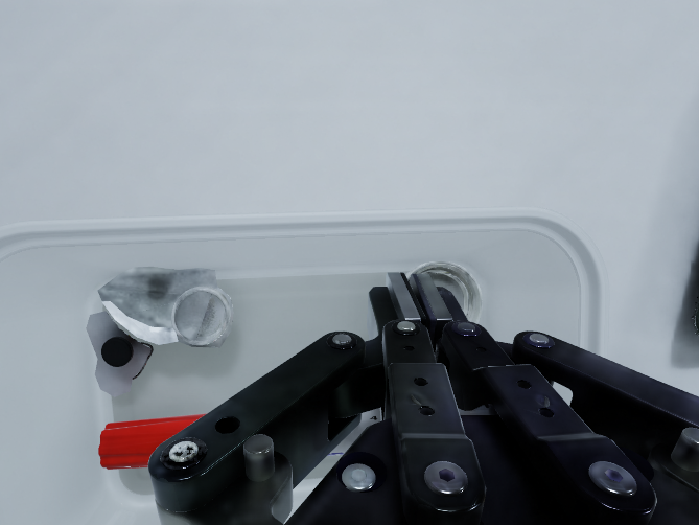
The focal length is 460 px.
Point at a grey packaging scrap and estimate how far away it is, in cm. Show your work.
Pixel: (137, 292)
Edge pixels: (102, 302), (232, 309)
Apparent span = sqrt((232 - 102)^2 + (309 - 302)^2) = 130 px
True span: about 4.1 cm
Depth = focal length * true span / apparent span = 460 * 4.1 / 130 = 14.5 cm
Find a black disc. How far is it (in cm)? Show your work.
Pixel: (115, 351)
Edge pixels: (117, 336), (117, 367)
Apparent span = 367 - 336 = 31 px
True span: about 1.0 cm
Depth = focal length * true span / apparent span = 460 * 1.0 / 31 = 14.8 cm
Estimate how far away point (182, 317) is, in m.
0.15
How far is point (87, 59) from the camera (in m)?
0.15
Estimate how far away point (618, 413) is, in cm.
10.2
